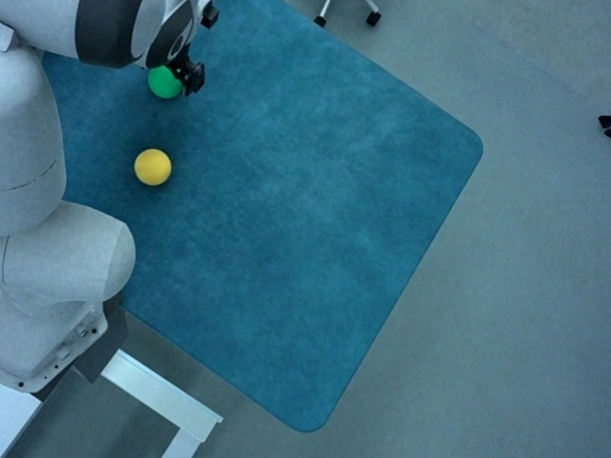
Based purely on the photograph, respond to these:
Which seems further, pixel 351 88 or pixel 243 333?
pixel 351 88

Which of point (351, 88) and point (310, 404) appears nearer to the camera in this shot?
point (310, 404)

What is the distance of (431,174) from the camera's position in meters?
1.250

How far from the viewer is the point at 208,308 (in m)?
1.065

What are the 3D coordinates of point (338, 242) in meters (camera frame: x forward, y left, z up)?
(1.159, -0.059, -0.024)

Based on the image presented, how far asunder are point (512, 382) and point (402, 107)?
1052 mm

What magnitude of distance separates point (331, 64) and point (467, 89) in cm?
110.2

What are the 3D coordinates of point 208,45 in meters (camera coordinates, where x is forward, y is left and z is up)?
(1.223, 0.189, 0.359)

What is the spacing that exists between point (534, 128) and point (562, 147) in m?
0.117

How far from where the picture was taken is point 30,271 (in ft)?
2.167

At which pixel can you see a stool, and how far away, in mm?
(321, 20), 2124 mm

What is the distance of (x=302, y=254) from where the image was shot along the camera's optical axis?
113.5cm

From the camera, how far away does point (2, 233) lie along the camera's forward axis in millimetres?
580

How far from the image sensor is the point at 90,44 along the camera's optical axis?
1.512ft

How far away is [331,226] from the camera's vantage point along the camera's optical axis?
1.166 meters

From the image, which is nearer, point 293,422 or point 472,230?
point 293,422

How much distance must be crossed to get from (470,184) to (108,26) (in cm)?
180.5

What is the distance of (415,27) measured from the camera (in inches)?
89.42
